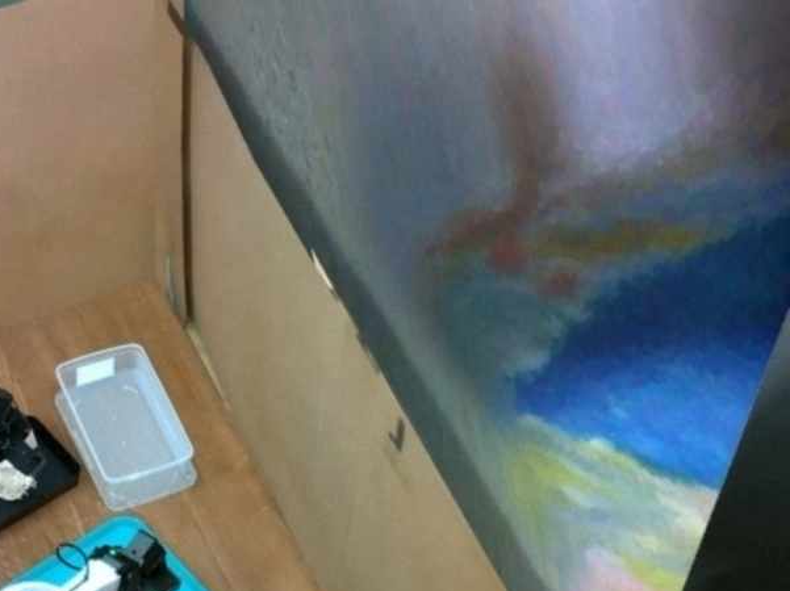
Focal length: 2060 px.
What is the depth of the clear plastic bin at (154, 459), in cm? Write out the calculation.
True size ≈ 19.1 cm
Edges: (81, 442), (169, 401)
Size in the image = √((169 - 81)² + (442 - 401)²) = 97 px
Depth = focal length · true size / size in the image = 2060 · 19.1 / 97 = 405.6 cm
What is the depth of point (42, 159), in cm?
396.7
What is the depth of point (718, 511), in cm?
258.0
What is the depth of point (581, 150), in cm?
258.2
